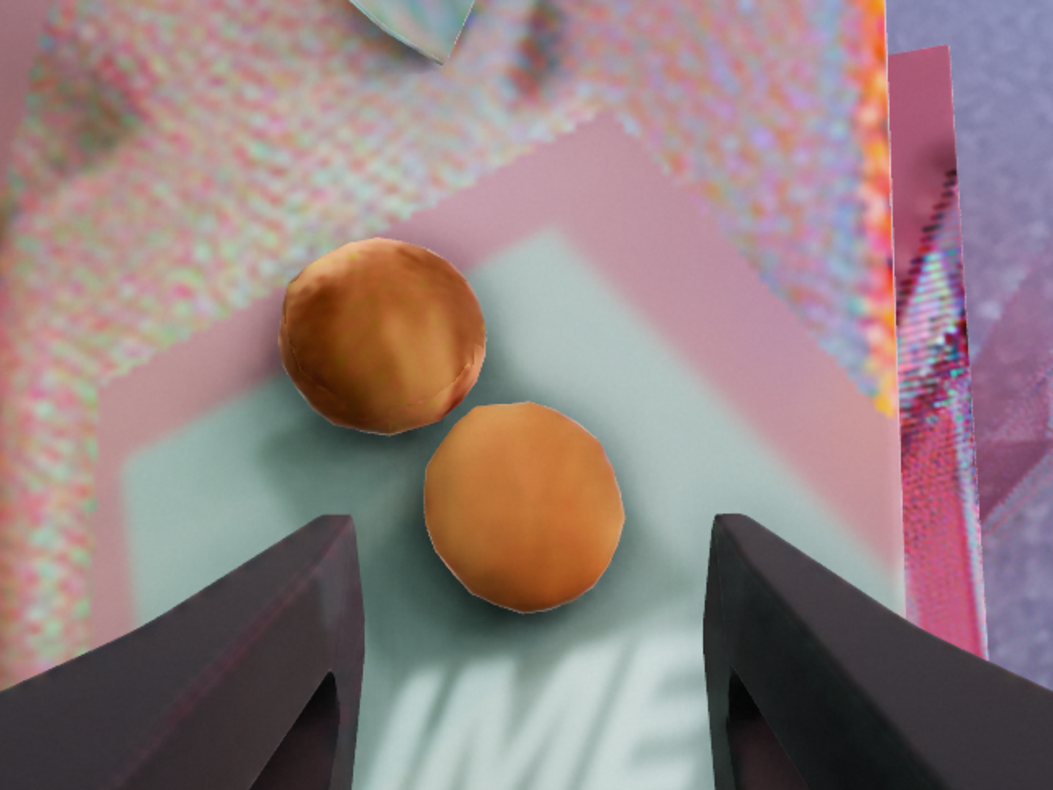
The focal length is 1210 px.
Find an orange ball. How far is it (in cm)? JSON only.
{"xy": [530, 466], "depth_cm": 12.3}
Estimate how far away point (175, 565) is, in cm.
13.2
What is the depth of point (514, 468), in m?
0.122
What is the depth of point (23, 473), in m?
0.134
